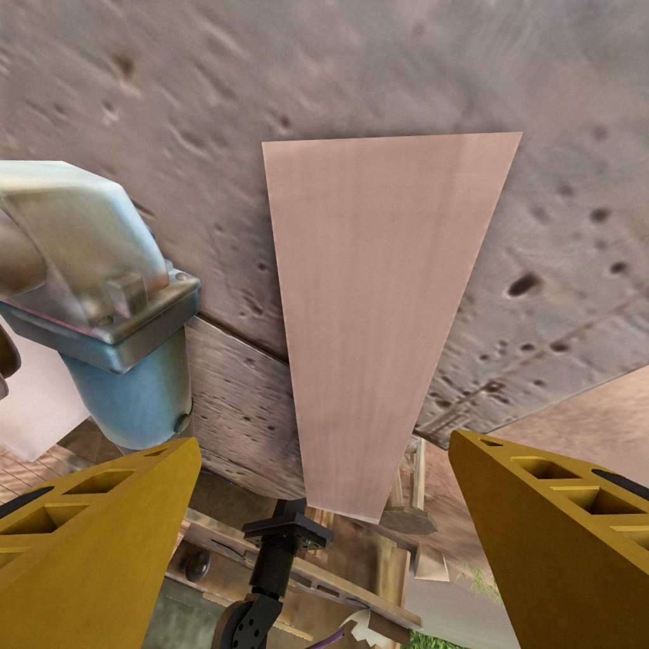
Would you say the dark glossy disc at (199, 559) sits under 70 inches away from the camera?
Yes

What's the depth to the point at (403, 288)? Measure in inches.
3.7 inches

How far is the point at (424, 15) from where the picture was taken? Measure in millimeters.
70 millimeters

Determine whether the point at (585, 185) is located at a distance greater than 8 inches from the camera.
No

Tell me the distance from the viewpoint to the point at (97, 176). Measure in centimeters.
9.0 centimeters

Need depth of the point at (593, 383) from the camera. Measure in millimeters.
125 millimeters

